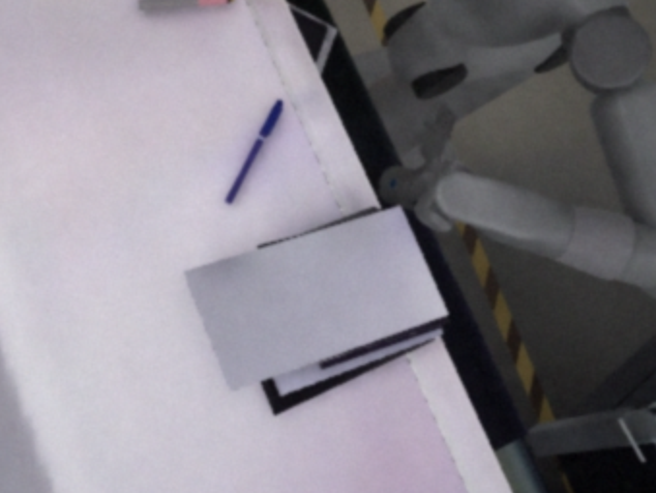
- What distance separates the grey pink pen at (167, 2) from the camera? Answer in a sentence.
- In this image, the depth of the grey pink pen at (167, 2) is roughly 106.0cm.
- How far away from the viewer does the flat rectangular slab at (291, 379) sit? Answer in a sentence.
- The camera depth at the flat rectangular slab at (291, 379) is 97.3cm.
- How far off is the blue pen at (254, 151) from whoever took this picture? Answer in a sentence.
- The camera depth at the blue pen at (254, 151) is 104.8cm.
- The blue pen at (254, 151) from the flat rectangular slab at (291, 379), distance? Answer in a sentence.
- The distance from the blue pen at (254, 151) to the flat rectangular slab at (291, 379) is 26.5cm.
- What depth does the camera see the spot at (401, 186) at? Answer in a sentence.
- The distance from the camera to the spot at (401, 186) is 129.2cm.
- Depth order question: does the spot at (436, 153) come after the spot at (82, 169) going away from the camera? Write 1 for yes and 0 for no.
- 1
